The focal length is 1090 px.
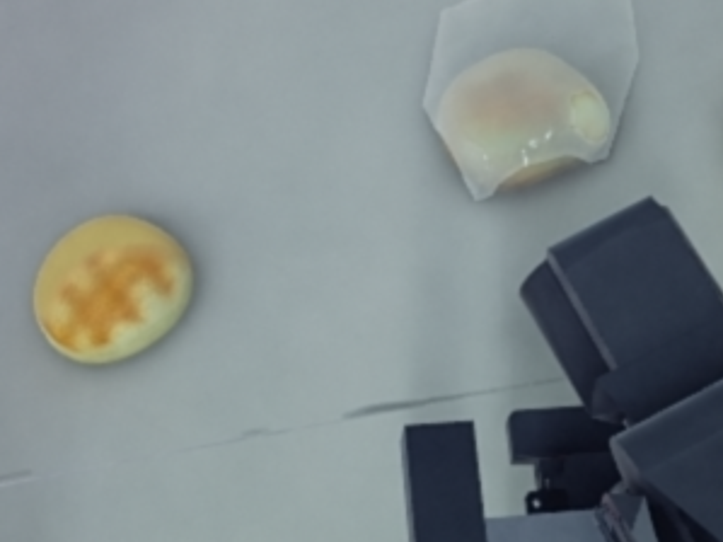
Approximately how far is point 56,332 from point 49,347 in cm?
3.3

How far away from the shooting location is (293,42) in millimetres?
758

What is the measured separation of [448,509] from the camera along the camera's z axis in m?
0.38

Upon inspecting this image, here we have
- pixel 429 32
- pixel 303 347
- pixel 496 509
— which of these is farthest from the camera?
pixel 429 32

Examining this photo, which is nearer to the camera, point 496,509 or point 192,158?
point 496,509

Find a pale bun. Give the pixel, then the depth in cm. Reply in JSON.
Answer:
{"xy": [530, 81], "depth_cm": 65.2}

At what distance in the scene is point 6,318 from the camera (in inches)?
28.39

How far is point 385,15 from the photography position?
0.75 metres

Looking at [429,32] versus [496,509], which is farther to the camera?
[429,32]

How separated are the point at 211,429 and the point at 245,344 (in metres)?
0.06

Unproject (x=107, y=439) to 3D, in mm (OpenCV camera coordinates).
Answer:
(-153, 102, 666)

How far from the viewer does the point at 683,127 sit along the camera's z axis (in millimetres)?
657

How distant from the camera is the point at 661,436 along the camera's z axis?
0.25 m

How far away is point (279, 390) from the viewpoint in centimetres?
65.1

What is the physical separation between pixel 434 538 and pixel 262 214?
0.37m

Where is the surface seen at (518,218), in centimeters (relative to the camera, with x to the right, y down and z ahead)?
(9.5, -3.1, 65.9)

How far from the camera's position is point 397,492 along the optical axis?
1.989 feet

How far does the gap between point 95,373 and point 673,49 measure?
0.41 meters
